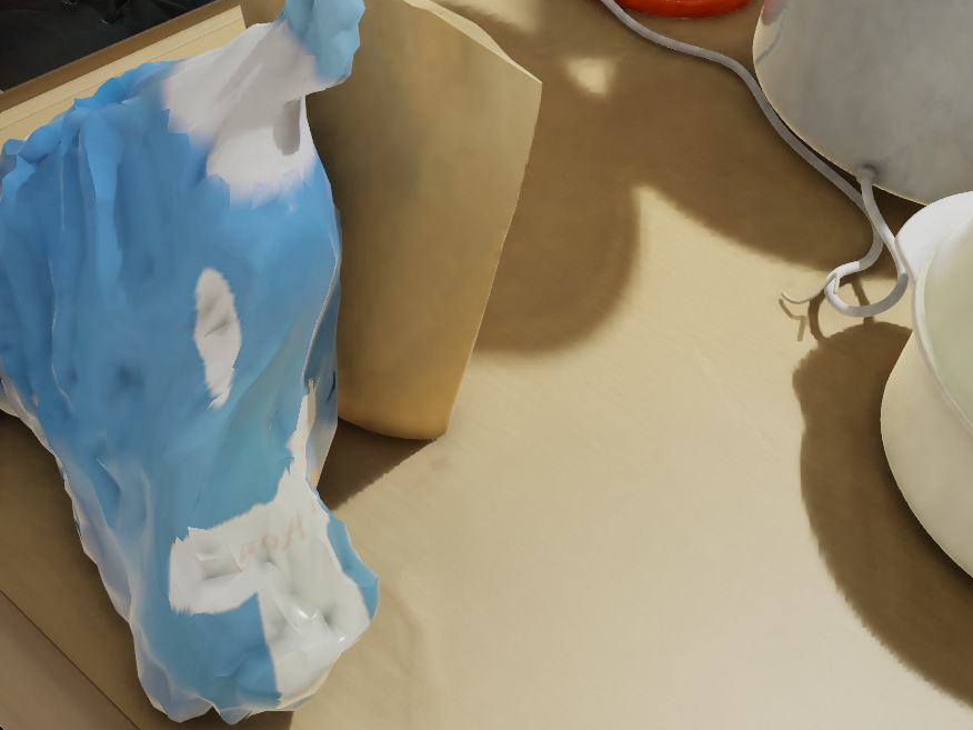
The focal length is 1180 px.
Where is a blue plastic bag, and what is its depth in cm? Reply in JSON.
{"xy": [199, 409], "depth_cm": 38.0}
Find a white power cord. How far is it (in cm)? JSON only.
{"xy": [880, 306], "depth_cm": 60.3}
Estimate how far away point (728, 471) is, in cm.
54.4
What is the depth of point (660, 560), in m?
0.503
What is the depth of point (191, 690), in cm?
38.8
